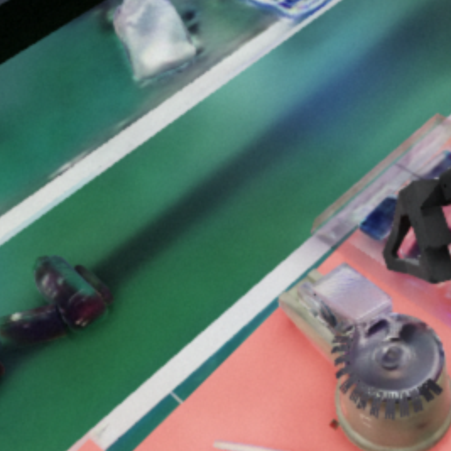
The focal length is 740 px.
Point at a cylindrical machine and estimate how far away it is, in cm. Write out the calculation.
Pixel: (397, 350)
Endpoints: (336, 377), (432, 328)
Span in pixels = sqrt((432 - 336)**2 + (377 - 328)**2) = 108 px
Physical span ~ 11.8 cm
Depth = focal length * physical span / span in pixels = 740 * 11.8 / 108 = 80.9 cm
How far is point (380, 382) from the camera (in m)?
0.779
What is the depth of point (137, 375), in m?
0.966
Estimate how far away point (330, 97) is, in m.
1.246
